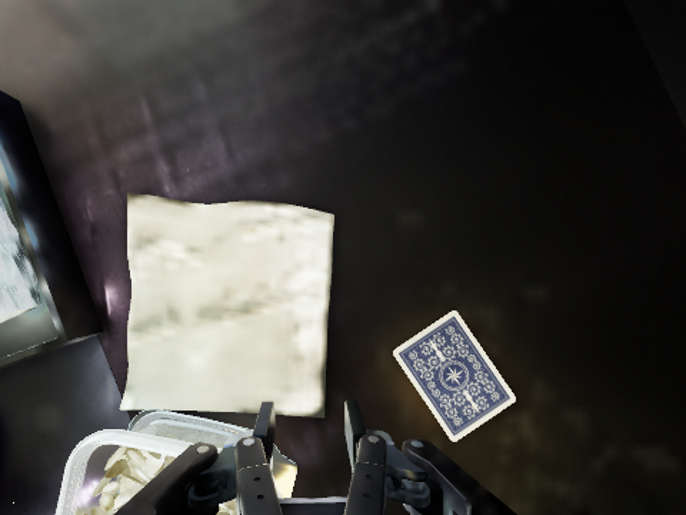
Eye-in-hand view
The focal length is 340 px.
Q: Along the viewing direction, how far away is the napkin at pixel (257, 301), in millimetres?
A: Approx. 280 mm.
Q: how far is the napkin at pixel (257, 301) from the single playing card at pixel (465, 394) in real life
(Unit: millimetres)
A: Approx. 185 mm.
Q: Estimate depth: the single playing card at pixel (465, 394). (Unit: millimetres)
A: Approx. 292 mm.
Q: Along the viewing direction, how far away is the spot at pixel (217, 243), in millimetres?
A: Approx. 277 mm.
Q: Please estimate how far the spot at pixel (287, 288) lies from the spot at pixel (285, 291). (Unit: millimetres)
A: Approx. 3 mm.
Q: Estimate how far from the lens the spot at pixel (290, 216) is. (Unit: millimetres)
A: Approx. 281 mm.
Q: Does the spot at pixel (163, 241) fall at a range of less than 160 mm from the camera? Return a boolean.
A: False
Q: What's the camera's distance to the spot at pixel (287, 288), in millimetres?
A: Approx. 282 mm.
